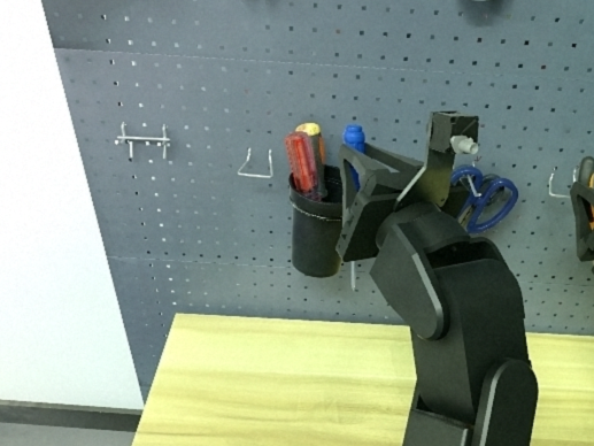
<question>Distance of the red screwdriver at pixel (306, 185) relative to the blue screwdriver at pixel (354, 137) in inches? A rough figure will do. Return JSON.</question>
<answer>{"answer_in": 5}</answer>
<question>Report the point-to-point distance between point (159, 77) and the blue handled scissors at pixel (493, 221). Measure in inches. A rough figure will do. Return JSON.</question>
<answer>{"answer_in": 16}</answer>
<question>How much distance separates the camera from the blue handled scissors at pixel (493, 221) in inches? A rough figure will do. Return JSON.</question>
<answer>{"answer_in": 26}</answer>
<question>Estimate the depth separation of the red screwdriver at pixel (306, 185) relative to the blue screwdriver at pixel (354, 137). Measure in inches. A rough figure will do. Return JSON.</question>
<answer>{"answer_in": 4}</answer>
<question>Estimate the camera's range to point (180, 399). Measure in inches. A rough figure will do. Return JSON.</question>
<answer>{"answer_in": 28}</answer>
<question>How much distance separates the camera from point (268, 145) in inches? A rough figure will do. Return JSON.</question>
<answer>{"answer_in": 26}</answer>
